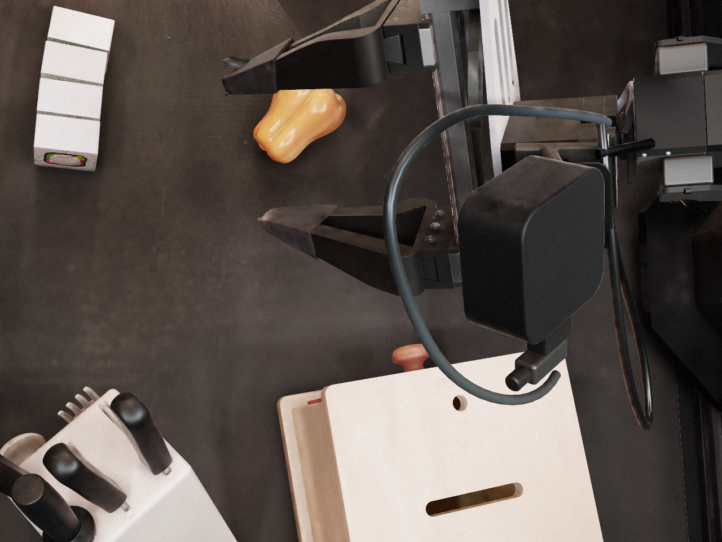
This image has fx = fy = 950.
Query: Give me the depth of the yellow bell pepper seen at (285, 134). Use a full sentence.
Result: The picture puts the yellow bell pepper seen at (285, 134) at a depth of 24.0 in.
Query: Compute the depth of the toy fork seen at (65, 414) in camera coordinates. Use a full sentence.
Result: The toy fork seen at (65, 414) lies at roughly 19.2 in from the camera.
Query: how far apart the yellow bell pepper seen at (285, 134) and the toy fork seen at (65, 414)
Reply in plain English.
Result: Straight-line distance, the yellow bell pepper seen at (285, 134) to the toy fork seen at (65, 414): 9.0 in.
